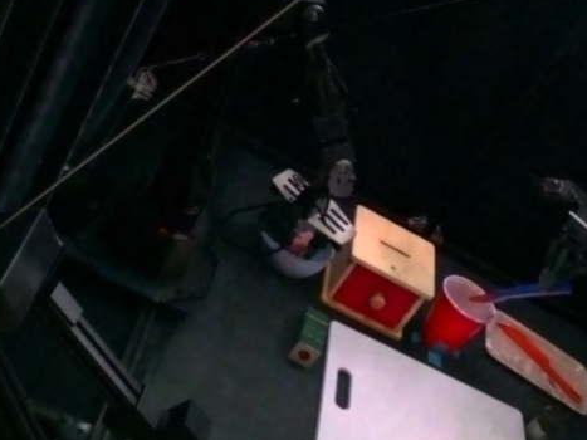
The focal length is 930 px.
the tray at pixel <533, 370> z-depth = 1.6 m.
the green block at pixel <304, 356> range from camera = 1.3 m.
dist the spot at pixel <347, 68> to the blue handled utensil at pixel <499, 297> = 0.5 m.
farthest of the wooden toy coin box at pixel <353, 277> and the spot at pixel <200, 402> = The wooden toy coin box at pixel <353, 277>.
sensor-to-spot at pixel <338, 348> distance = 1.4 m.
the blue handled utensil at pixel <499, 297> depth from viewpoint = 1.4 m.
